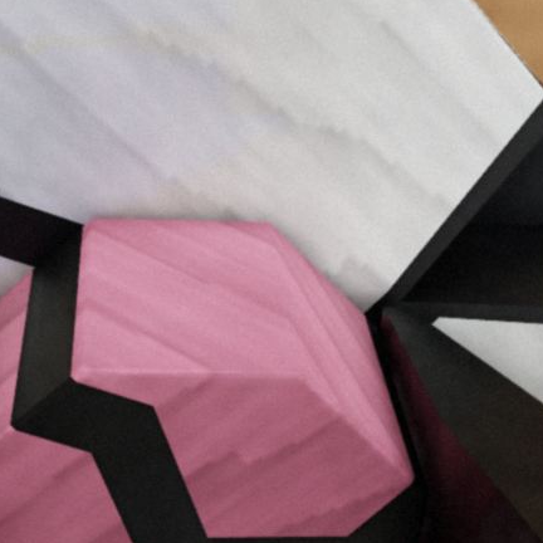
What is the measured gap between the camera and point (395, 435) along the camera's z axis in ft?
0.212

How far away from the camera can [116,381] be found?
57 millimetres

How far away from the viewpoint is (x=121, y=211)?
0.070 meters

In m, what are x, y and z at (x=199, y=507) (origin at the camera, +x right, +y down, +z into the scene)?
(-0.004, 0.013, 0.062)

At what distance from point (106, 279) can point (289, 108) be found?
0.015 metres

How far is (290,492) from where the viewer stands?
6.2cm

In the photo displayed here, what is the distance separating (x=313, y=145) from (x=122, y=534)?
0.025 m

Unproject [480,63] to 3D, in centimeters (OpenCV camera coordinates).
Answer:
(1.2, -1.2, 6.8)

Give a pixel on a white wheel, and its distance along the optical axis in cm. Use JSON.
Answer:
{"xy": [190, 215], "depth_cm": 7.1}

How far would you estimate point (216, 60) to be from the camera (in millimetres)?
66

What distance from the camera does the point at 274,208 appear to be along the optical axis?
2.81 inches

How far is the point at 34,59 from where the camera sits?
0.212 feet

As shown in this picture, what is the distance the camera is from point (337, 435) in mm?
60
